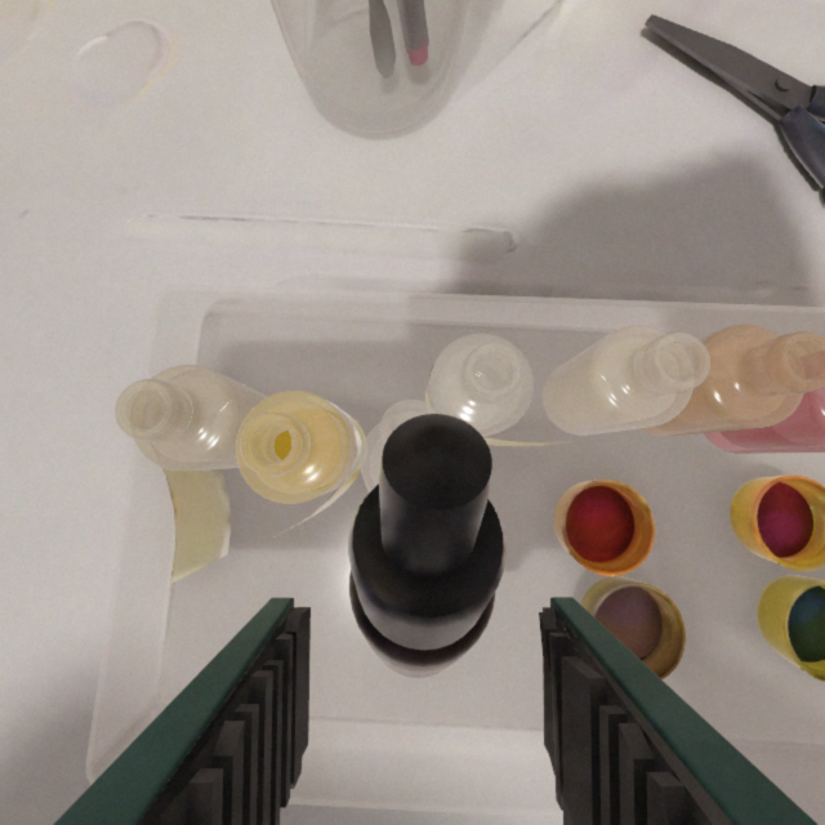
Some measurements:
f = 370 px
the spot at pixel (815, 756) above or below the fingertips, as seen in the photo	below
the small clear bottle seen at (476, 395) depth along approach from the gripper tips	1.2 cm
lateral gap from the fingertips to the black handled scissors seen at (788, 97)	13.3 cm right
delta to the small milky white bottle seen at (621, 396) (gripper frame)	4.6 cm right / 4.9 cm up / 1.9 cm forward
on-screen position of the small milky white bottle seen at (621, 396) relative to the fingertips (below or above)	above
